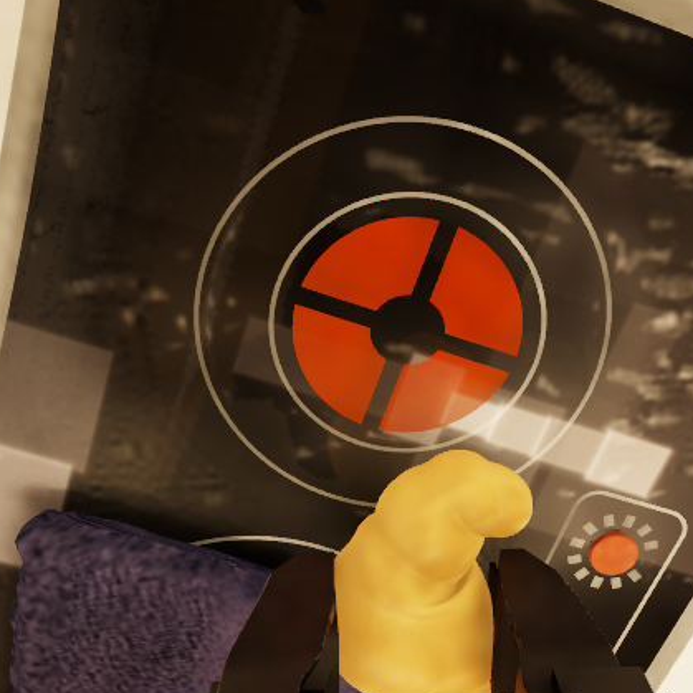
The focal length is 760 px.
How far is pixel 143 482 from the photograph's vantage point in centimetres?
18.0

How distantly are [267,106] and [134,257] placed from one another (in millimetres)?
42

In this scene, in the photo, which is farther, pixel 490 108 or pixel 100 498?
pixel 100 498

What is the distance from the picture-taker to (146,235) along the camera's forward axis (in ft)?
0.523

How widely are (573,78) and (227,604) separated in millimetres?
137

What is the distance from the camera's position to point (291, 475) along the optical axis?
18.0 cm

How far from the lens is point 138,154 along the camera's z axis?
154mm

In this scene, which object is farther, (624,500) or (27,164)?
(624,500)

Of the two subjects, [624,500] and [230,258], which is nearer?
[230,258]

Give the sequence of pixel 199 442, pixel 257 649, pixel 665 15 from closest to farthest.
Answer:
1. pixel 257 649
2. pixel 665 15
3. pixel 199 442

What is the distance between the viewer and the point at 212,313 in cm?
16.6

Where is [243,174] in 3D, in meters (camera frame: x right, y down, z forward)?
(-0.021, -0.035, 0.155)

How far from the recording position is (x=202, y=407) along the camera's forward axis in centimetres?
17.4

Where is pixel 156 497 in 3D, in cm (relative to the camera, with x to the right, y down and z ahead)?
(-4.6, 3.6, 18.2)

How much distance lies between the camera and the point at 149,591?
17.5 centimetres

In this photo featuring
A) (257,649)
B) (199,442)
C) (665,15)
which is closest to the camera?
(257,649)

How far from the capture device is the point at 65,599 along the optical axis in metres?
0.174

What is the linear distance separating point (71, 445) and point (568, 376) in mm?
115

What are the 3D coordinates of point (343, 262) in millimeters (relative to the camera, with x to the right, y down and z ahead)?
(-1, -18, 162)

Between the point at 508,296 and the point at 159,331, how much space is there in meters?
0.076

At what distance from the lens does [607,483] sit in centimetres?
18.1

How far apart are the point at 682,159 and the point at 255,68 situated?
0.286 feet

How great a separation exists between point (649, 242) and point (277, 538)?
109 millimetres
